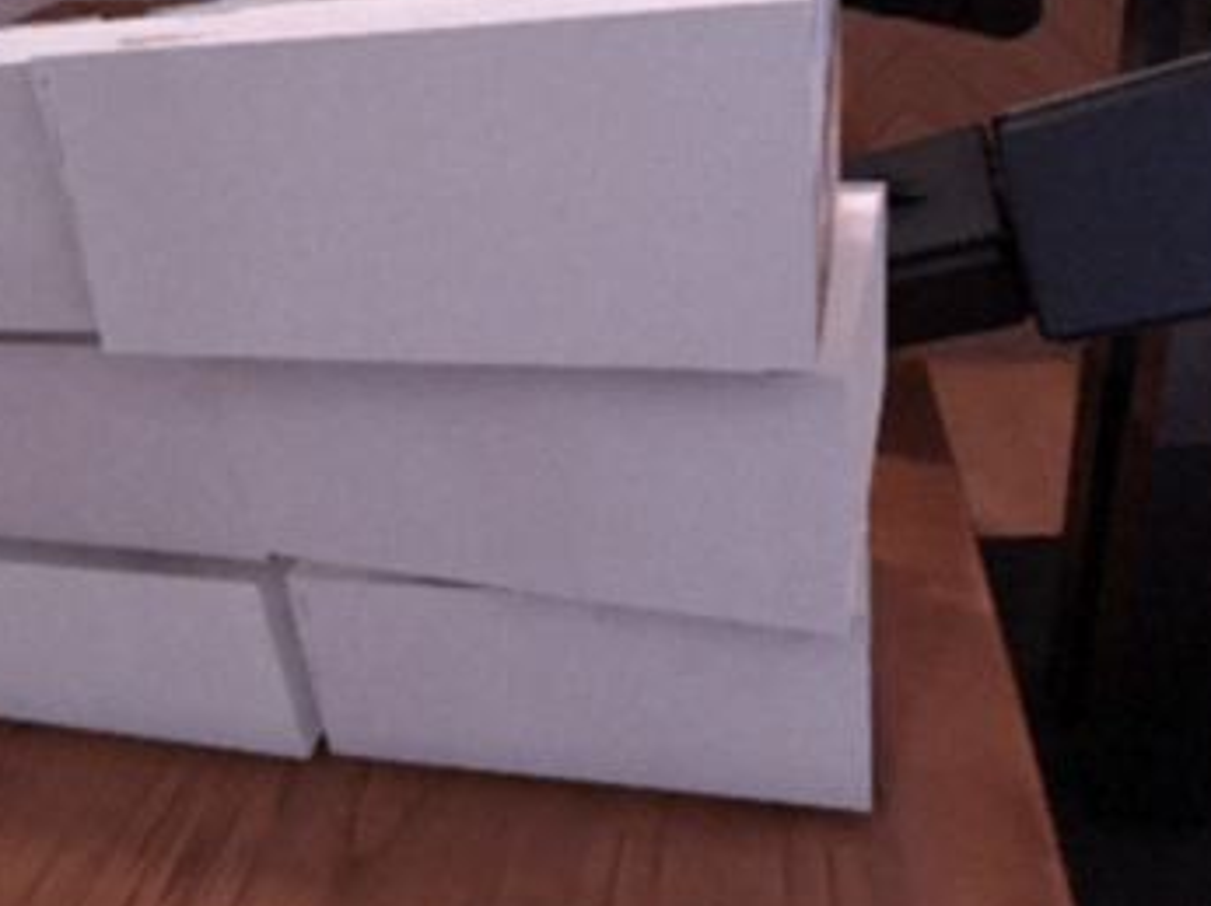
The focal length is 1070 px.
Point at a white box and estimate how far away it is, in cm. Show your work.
Location: (561, 239)
Endpoints: (56, 159), (840, 159)
Size in pixels = 840 − 56 = 784 px
True size ≈ 16.4 cm
Distance from the camera = focal length × true size ÷ size in pixels = 1070 × 16.4 ÷ 784 = 22.4 cm
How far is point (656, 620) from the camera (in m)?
0.28
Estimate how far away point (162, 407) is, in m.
0.29
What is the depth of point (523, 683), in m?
0.30
